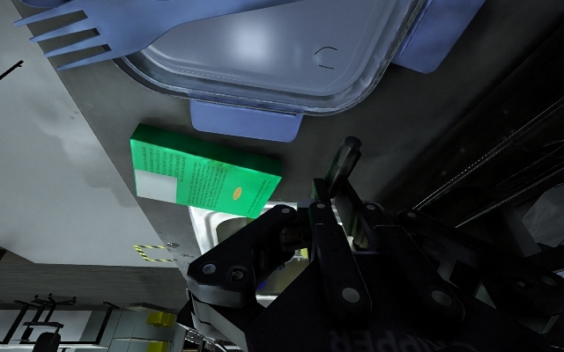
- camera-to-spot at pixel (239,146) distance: 219 mm
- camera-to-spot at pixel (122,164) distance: 236 mm
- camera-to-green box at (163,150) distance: 192 mm
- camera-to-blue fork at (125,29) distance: 124 mm
